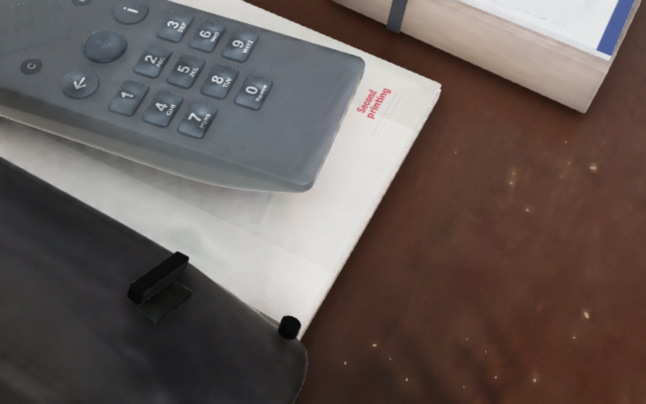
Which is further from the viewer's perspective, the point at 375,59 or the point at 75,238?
the point at 375,59

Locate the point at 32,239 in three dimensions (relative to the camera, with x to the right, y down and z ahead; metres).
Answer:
(-0.057, 0.007, 0.157)

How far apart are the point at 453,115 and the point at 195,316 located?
12.7 cm

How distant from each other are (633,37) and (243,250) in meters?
0.173

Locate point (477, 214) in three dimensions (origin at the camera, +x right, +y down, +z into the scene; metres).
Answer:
(0.044, 0.004, 0.229)

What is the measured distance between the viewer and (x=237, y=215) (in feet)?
0.693

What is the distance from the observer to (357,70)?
20.7 centimetres

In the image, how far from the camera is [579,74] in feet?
0.823

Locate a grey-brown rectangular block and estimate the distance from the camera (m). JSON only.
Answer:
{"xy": [457, 36], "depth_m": 0.264}

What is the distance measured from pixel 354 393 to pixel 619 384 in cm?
6.7

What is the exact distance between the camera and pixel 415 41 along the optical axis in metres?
0.273

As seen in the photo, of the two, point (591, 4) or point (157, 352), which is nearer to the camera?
point (157, 352)

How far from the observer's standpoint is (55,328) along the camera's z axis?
145 millimetres

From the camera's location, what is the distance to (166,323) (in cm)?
15.2

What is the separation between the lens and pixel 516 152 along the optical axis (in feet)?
0.809

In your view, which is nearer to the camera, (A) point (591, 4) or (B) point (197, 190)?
(B) point (197, 190)

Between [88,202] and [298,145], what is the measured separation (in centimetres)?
5.8

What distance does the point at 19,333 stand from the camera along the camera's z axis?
14.5cm
